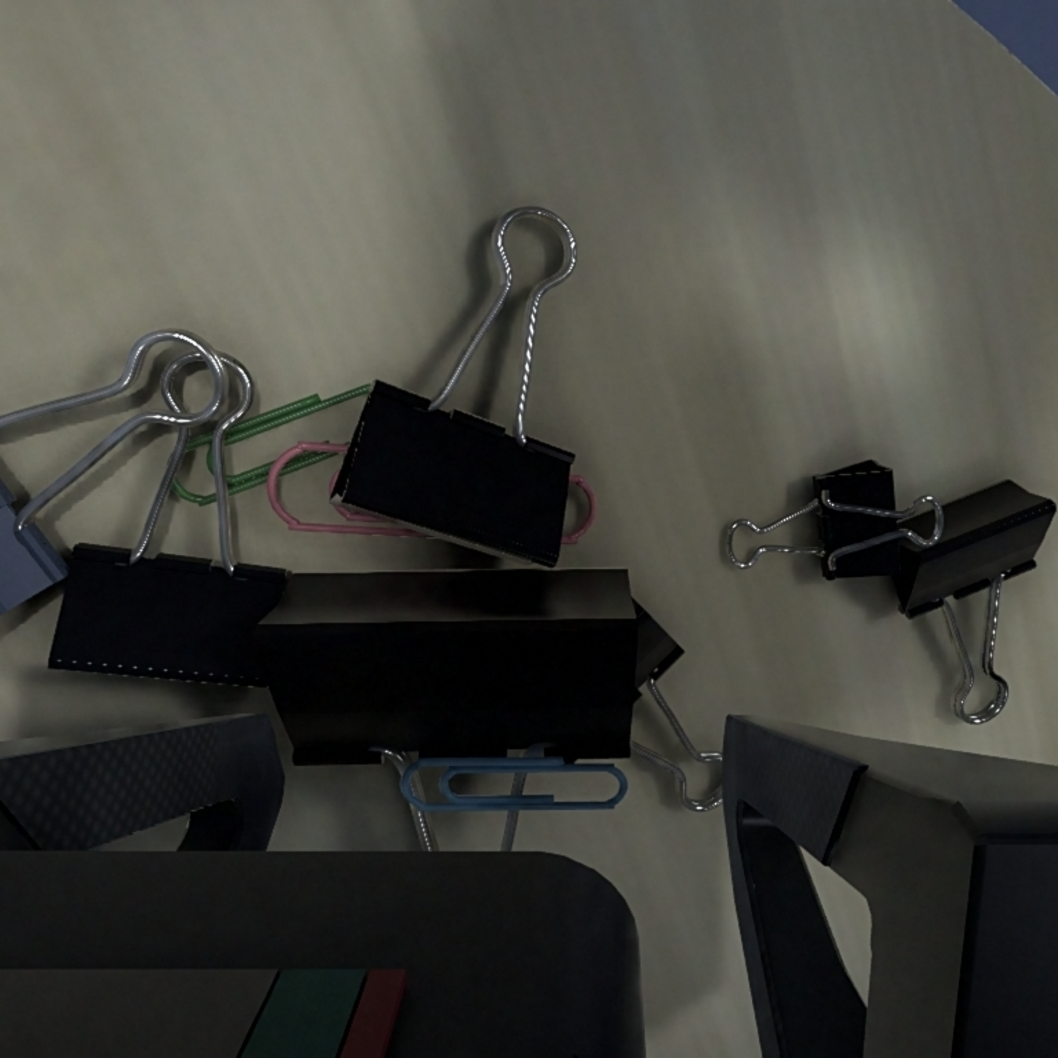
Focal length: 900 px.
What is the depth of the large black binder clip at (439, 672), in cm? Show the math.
True span ≈ 5.1 cm
Opposite edges: (264, 675), (634, 669)
Apparent span = √((634 - 264)² + (675 - 669)²) = 370 px
Depth = focal length × true span / apparent span = 900 × 5.1 / 370 = 12.4 cm
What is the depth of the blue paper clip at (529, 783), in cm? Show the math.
True span ≈ 3.4 cm
Opposite edges: (401, 785), (628, 782)
Apparent span = √((628 - 401)² + (785 - 782)²) = 227 px
Depth = focal length × true span / apparent span = 900 × 3.4 / 227 = 13.5 cm
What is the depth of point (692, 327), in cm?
14.9
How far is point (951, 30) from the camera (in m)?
0.150
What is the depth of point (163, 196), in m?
0.124
